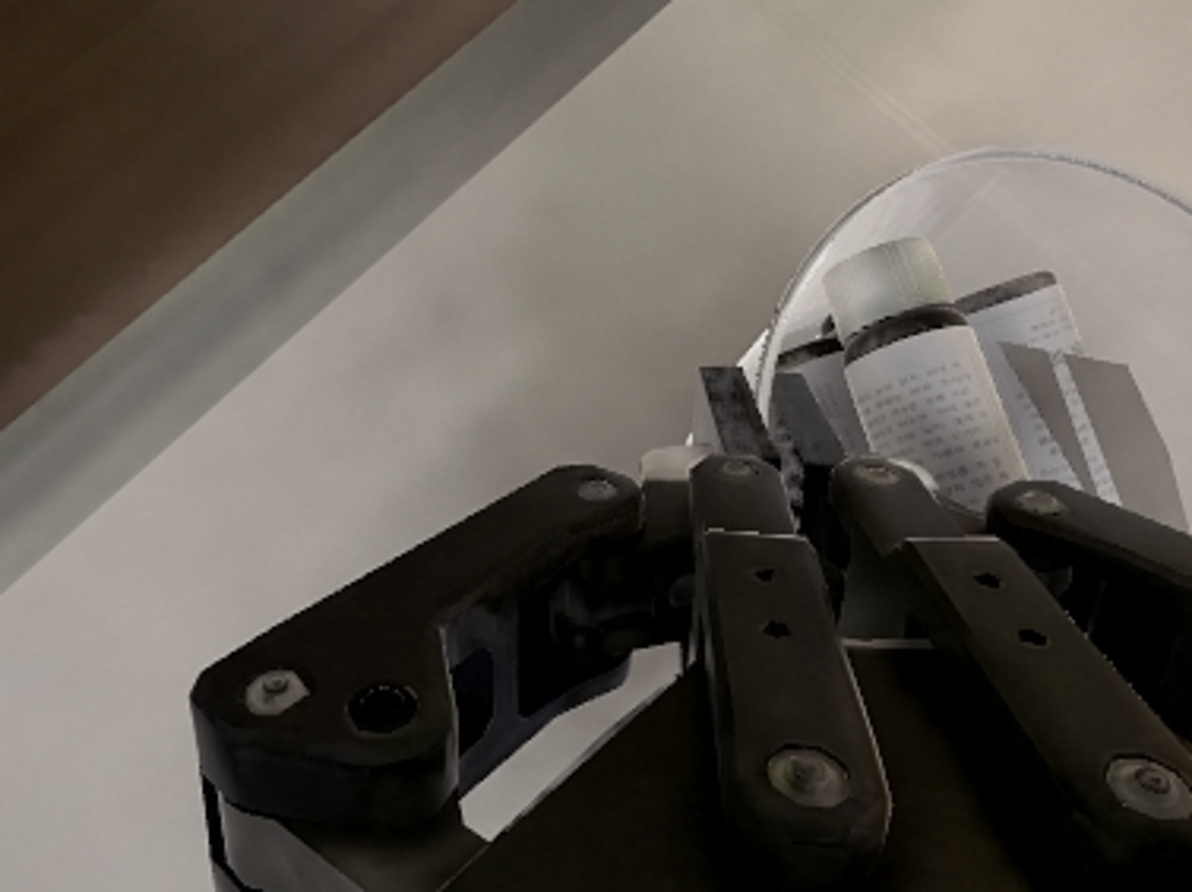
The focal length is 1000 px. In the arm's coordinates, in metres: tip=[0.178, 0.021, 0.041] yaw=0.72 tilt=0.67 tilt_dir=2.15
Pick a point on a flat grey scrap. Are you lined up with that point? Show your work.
Flat grey scrap: at (1152, 476)
Going straight down, the gripper lands at: (647, 492)
Gap right in the picture ≈ 0.086 m
Gap up in the picture ≈ -0.004 m
Picture right, in the arm's axes = (cos(yaw), sin(yaw)) = (cos(0.72), sin(0.72)) = (0.752, 0.659)
Picture up, in the arm's axes = (-sin(yaw), cos(yaw)) = (-0.659, 0.752)
Move = gap right * picture right + gap up * picture up = 0.086 * (0.752, 0.659) + (-0.004) * (-0.659, 0.752) = (0.067, 0.054) m
Target = tip + move = (0.178, 0.021) + (0.067, 0.054) = (0.245, 0.075) m
Length of the move = sqrt(0.067^2 + 0.054^2) = 0.086 m
Lined up (within 0.02 m)? 0.086 >= 0.02, so no
